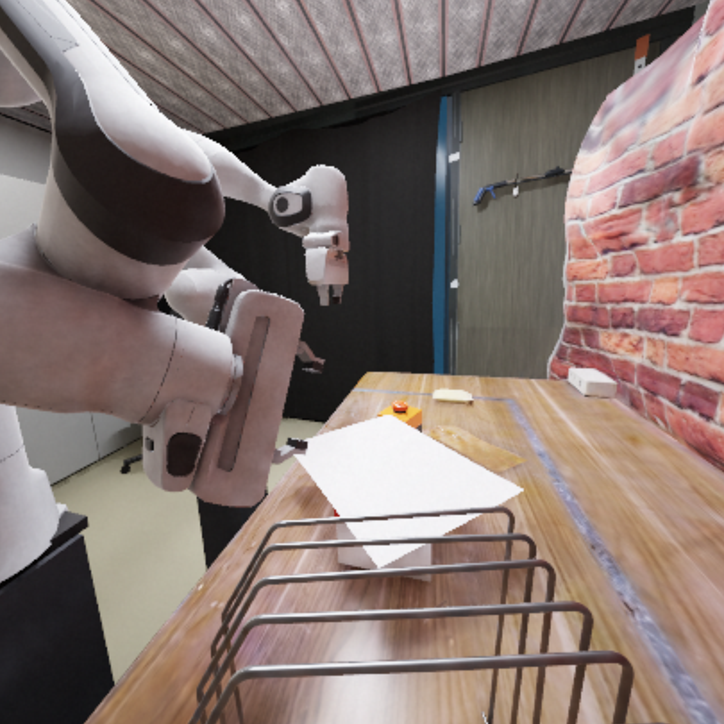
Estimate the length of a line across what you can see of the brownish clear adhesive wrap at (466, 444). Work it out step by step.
Actual span ≈ 19.4 cm
Edges: (429, 427), (514, 466)
Span in the image = √((514 - 429)² + (466 - 427)²) = 94 px
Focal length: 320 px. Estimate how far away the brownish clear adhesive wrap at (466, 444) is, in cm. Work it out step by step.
Depth = focal length × actual span / span in the image = 320 × 19.4 / 94 = 66.0 cm
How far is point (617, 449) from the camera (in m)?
0.62
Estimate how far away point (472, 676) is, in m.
0.28
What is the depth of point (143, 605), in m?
1.26
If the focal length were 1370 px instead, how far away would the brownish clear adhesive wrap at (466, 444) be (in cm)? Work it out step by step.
Depth = focal length × actual span / span in the image = 1370 × 19.4 / 94 = 282.7 cm
